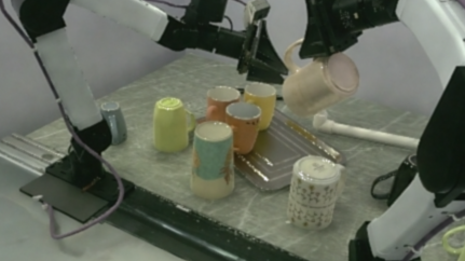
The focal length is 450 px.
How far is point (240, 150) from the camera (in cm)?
107.0
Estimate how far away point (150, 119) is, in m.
1.208
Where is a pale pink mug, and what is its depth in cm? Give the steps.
Position in the image: (326, 86)
Opposite edges: (281, 90), (348, 56)
Size in the image = sqrt((348 - 281)^2 + (90 - 56)^2) = 75 px
Real size: about 13.3 cm
Distance from the camera = focal length * real size / size in the image = 450 * 13.3 / 75 = 79.8 cm
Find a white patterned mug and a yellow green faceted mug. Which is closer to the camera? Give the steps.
White patterned mug: at (313, 210), depth: about 84.2 cm
Yellow green faceted mug: at (173, 118), depth: about 103.0 cm
Comparison: 84.2 < 103.0
Closer to the camera: white patterned mug
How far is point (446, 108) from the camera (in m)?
0.415
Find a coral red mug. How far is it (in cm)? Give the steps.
Position in the image: (247, 120)
Opposite edges: (243, 102), (243, 154)
Size in the image = 154 - 102 = 52 px
Real size: about 12.3 cm
Distance from the camera = focal length * real size / size in the image = 450 * 12.3 / 52 = 106.4 cm
